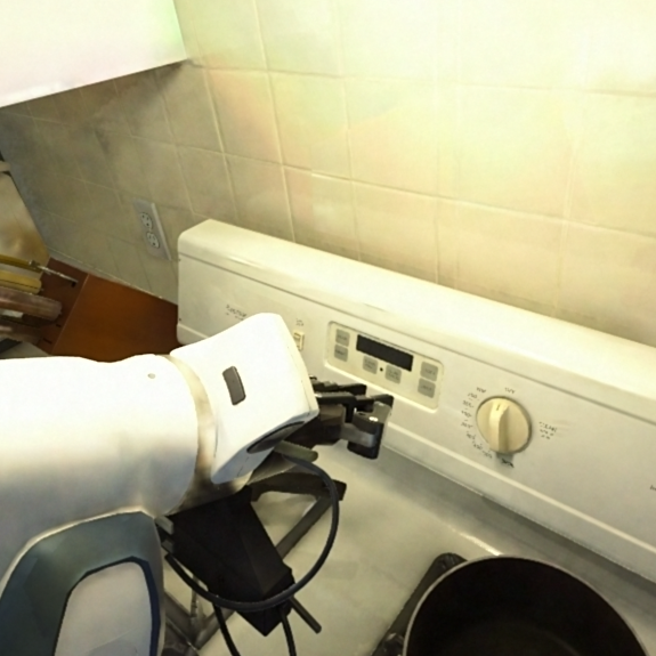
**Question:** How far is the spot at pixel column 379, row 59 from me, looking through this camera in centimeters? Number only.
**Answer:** 50.6

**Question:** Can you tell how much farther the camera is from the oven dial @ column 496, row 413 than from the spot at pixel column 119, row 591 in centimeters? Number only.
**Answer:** 23.2

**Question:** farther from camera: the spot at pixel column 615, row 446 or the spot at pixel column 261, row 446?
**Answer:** spot at pixel column 615, row 446

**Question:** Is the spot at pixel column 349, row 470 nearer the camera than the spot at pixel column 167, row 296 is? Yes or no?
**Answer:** yes

